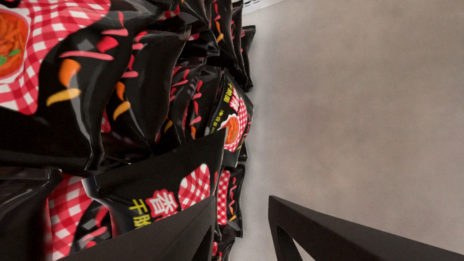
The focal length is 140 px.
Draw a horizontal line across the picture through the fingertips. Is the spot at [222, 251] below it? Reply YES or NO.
YES

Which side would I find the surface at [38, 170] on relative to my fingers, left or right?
Left

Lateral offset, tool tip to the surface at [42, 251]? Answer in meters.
0.122 meters left

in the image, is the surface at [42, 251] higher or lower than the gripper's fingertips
Lower

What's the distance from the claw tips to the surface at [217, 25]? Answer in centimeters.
Approximately 26.0 centimeters

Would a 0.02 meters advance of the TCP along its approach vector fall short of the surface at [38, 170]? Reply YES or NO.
NO

